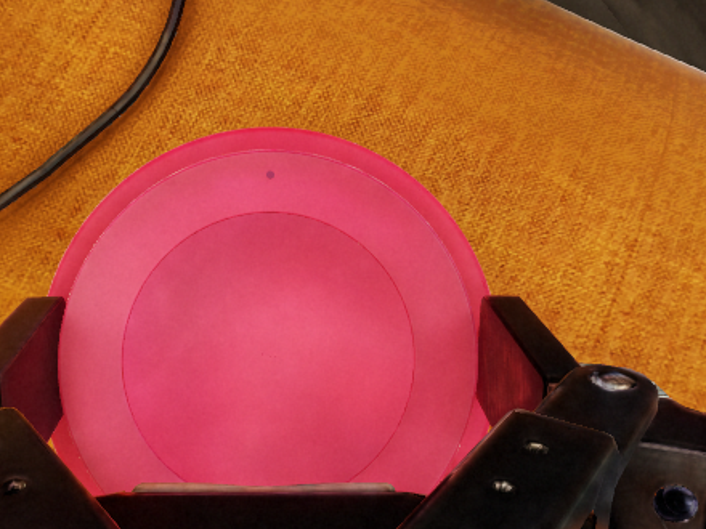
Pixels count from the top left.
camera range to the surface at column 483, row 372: 145 mm
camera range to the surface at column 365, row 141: 306 mm
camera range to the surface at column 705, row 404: 300 mm
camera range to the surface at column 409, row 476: 140 mm
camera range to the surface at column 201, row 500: 80 mm
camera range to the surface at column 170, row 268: 140 mm
